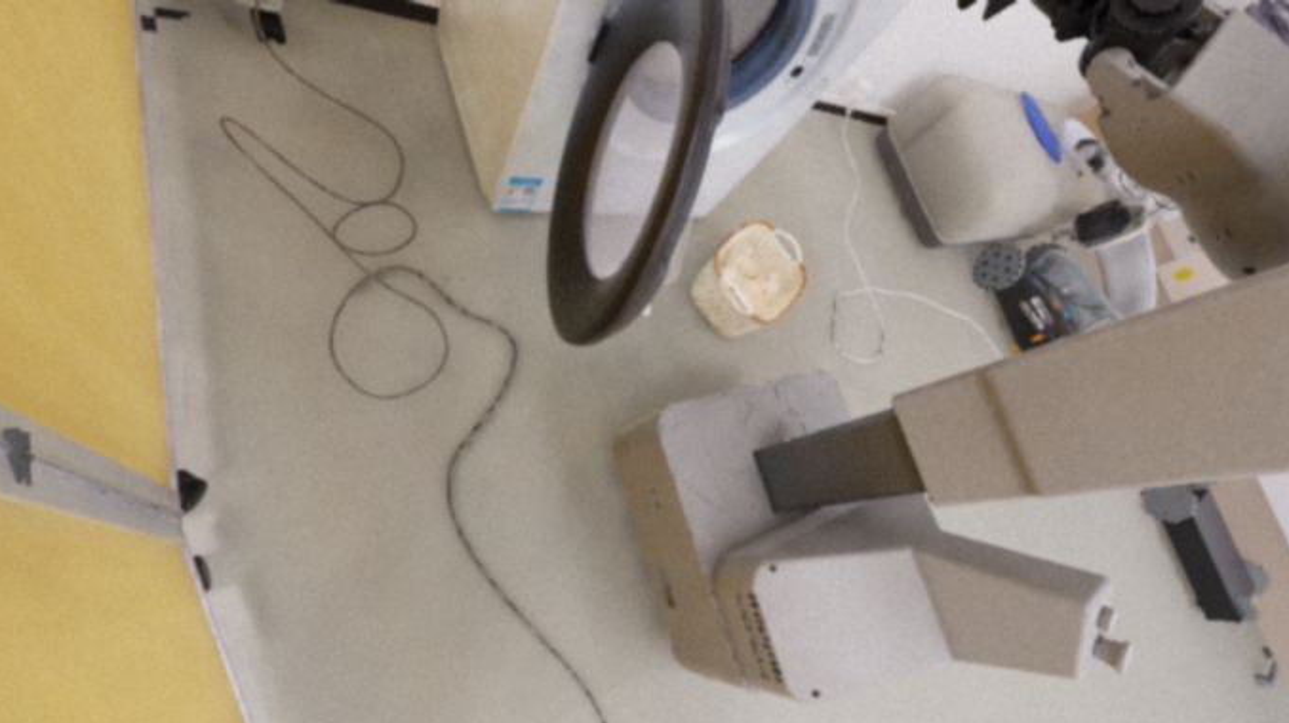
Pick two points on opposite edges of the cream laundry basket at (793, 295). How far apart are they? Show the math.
Actual span ~ 32.3 cm
Opposite edges: (710, 321), (793, 238)
Span in pixels = sqrt((793 - 710)**2 + (321 - 238)**2) = 117 px
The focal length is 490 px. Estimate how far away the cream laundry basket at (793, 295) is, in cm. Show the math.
Distance from the camera = focal length * actual span / span in pixels = 490 * 32.3 / 117 = 135.3 cm
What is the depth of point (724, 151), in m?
1.081
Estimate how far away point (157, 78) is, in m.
0.826
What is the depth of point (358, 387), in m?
0.835
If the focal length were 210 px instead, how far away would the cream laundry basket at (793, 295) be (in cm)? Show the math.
Distance from the camera = focal length * actual span / span in pixels = 210 * 32.3 / 117 = 58.0 cm
